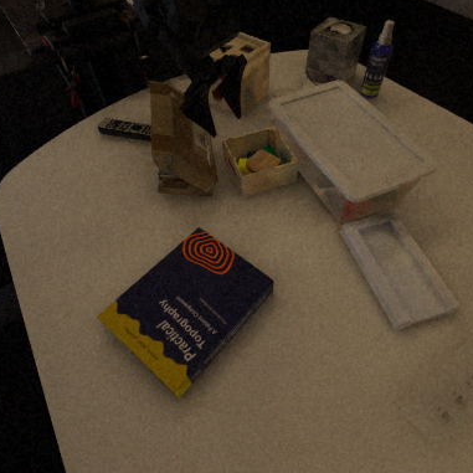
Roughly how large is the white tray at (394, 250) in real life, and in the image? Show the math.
True span ≈ 21.6 cm
Edges: (370, 217), (428, 318)
Apparent span = √((428 - 370)² + (318 - 217)²) = 116 px
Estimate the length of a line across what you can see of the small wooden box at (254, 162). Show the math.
True span ≈ 14.9 cm
Edges: (228, 170), (291, 151)
Apparent span = √((291 - 228)² + (170 - 151)²) = 66 px
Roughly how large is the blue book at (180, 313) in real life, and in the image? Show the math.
True span ≈ 23.9 cm
Edges: (137, 358), (238, 255)
Apparent span = √((238 - 137)² + (358 - 255)²) = 144 px
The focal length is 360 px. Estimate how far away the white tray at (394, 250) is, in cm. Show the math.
Distance = focal length × true span / apparent span = 360 × 21.6 / 116 = 67.0 cm
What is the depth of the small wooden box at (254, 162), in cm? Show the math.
Distance = focal length × true span / apparent span = 360 × 14.9 / 66 = 81.3 cm
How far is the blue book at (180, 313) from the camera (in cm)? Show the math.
Distance = focal length × true span / apparent span = 360 × 23.9 / 144 = 59.8 cm
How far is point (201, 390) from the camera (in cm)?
56.8
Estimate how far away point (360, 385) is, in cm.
56.7
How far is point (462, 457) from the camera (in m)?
0.507
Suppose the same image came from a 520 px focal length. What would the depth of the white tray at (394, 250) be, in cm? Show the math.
Distance = focal length × true span / apparent span = 520 × 21.6 / 116 = 96.8 cm
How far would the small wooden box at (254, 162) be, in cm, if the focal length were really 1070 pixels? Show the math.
Distance = focal length × true span / apparent span = 1070 × 14.9 / 66 = 241.6 cm
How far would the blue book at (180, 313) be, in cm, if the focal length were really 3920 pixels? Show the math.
Distance = focal length × true span / apparent span = 3920 × 23.9 / 144 = 650.6 cm
